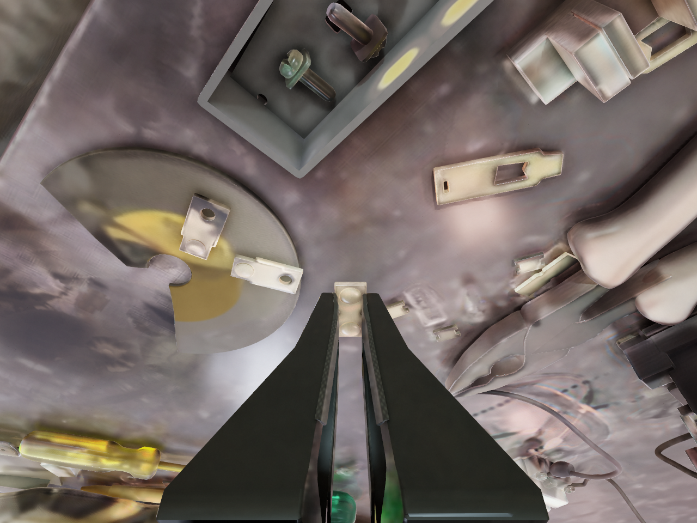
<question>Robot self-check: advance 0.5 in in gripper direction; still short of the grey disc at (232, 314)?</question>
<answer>yes</answer>
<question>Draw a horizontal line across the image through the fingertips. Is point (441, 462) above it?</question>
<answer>no</answer>
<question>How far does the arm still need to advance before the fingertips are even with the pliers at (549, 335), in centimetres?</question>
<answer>1.6 cm</answer>
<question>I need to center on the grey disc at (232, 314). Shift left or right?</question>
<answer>left</answer>
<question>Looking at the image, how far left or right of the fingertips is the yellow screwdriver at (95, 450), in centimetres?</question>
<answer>left: 14.4 cm</answer>
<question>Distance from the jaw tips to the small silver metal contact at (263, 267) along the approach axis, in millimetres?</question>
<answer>26 mm</answer>
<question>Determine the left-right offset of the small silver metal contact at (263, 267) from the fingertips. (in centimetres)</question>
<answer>left: 3.2 cm</answer>
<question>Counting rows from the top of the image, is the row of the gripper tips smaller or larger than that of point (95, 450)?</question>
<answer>smaller</answer>
